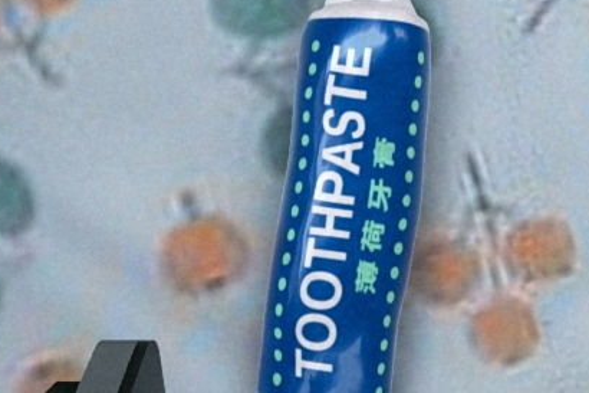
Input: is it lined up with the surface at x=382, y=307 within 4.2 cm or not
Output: no
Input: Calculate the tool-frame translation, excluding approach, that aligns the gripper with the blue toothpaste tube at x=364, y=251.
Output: Go 2.2 cm to the left and 5.9 cm down.
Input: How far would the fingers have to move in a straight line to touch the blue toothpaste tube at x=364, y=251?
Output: Around 13.2 cm, I'd say.
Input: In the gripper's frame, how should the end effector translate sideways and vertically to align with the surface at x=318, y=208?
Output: The in-plane displacement from the gripper axis to the surface at x=318, y=208 amounts to 3.5 cm to the left and 4.9 cm down.
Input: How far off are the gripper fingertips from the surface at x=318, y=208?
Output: 13.6 cm in a straight line.
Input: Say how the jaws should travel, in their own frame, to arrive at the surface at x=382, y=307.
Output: The fingertips will meet the surface at x=382, y=307 after a gripper-frame move of 1.7 cm to the left, 7.3 cm down and 11.0 cm forward.
